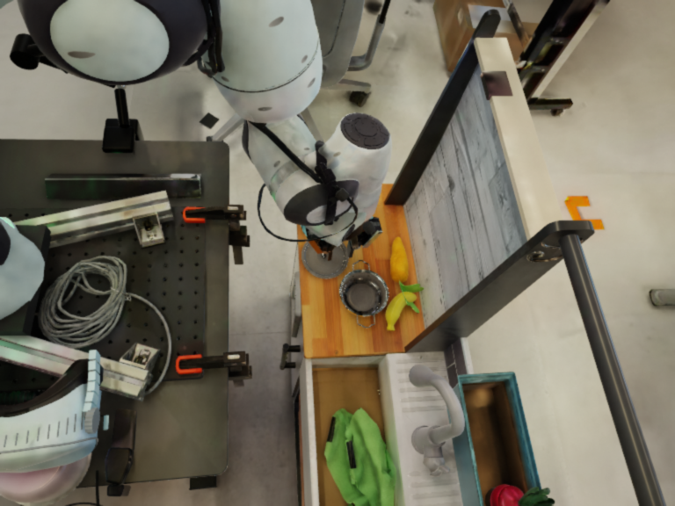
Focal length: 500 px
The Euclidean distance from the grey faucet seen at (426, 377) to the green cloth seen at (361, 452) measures 0.265 m.
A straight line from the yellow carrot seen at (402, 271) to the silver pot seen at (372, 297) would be 0.080 m long.
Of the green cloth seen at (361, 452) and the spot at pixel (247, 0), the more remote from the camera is the green cloth seen at (361, 452).
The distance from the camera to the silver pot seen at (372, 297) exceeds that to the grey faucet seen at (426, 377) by 0.235 m.
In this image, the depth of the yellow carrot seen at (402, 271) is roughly 1.018 m.
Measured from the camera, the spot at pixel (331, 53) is 1.378 m away.
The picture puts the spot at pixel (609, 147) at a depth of 2.102 m.
